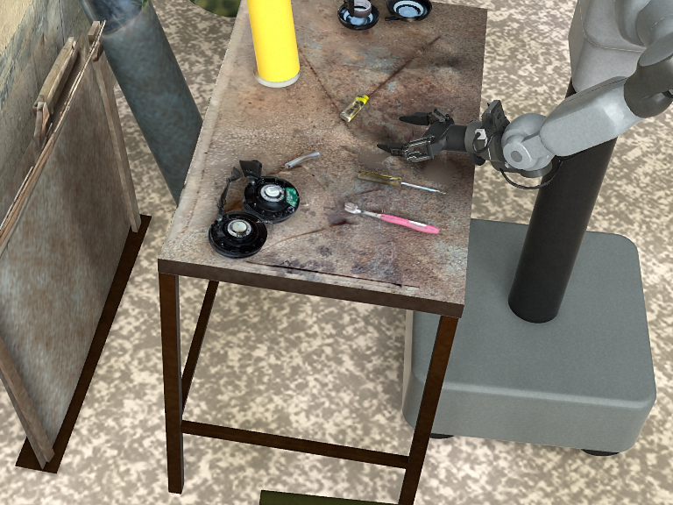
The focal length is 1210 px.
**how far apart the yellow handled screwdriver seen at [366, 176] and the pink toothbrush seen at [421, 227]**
about 0.6 ft

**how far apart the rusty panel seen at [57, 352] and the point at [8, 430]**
about 0.8 ft

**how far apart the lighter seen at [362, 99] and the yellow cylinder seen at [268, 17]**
about 0.9 ft

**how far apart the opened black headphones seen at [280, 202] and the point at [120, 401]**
about 3.1 ft

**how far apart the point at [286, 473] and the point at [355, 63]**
about 3.3 ft

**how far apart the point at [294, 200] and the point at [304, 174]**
about 0.4 ft

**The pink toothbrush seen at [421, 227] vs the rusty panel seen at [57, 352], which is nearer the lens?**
the pink toothbrush

